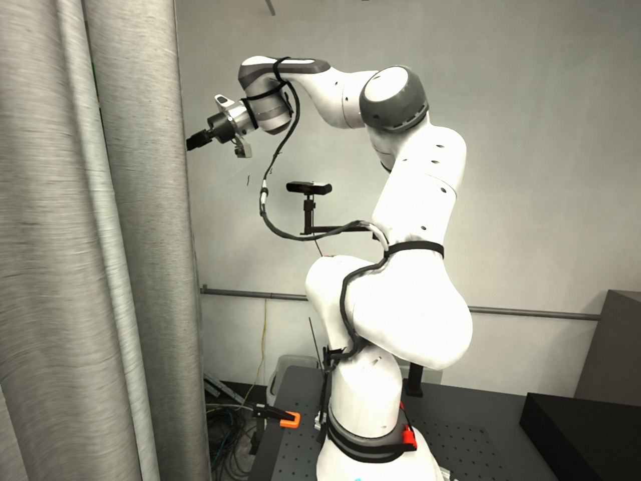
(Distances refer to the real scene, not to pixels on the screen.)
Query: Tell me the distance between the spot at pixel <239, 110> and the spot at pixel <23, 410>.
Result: 73.9 cm.
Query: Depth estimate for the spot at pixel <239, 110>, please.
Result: 71.5 cm.
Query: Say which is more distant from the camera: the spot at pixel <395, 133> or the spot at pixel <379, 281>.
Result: The spot at pixel <395, 133>.
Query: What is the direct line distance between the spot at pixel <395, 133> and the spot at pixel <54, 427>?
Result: 74.2 cm.
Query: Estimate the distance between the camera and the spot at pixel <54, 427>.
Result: 42.8 cm.
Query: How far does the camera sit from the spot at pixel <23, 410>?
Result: 39.2 cm.
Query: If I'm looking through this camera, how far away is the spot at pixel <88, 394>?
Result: 42.4 cm.
